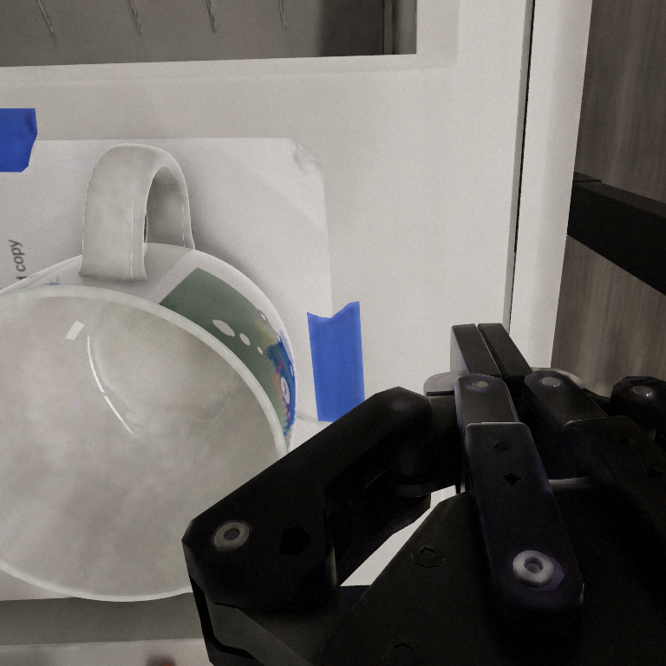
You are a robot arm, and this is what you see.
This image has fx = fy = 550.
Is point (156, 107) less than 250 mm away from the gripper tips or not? Yep
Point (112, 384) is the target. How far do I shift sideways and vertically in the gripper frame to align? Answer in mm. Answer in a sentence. The gripper should go 149 mm left and 48 mm down.
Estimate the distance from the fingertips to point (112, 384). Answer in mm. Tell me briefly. approx 173 mm
